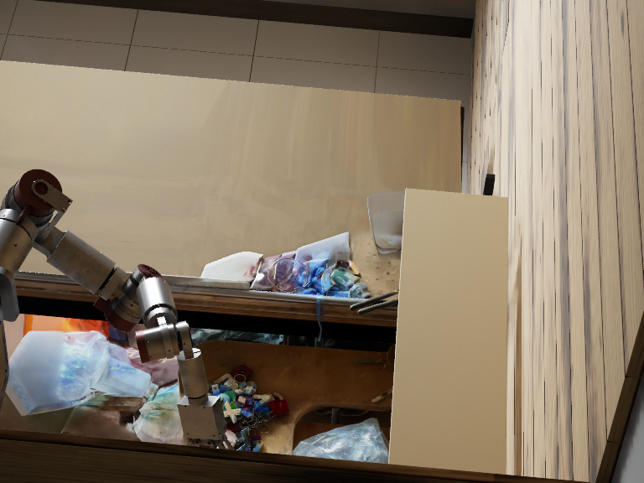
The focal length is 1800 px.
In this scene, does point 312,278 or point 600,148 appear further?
point 312,278

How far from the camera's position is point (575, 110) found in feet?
9.502

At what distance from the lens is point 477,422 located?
10.760ft

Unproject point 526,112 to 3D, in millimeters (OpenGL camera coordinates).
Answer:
(426, 269, -3756)

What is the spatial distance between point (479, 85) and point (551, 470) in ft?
8.701

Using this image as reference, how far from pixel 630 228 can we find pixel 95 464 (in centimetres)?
76.6

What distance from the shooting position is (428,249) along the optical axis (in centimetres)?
356.2

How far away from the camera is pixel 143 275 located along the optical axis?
3.800 meters

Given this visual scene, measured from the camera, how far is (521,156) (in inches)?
148.91

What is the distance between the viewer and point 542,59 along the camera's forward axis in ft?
11.493

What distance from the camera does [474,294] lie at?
3.488 meters

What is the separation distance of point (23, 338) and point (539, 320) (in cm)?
200.2

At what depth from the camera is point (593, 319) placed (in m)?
2.478

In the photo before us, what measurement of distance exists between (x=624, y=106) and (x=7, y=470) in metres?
0.953

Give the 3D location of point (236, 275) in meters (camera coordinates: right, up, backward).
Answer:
(-0.195, -0.077, -4.073)

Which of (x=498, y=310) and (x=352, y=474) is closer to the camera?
(x=352, y=474)

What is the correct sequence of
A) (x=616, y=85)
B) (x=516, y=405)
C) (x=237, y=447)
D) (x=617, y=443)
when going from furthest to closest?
1. (x=237, y=447)
2. (x=516, y=405)
3. (x=616, y=85)
4. (x=617, y=443)

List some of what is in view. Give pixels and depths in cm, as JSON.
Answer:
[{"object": "white plastic bag", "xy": [47, 358], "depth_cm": 464.5}, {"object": "white wrapper", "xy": [331, 246], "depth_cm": 417.5}]
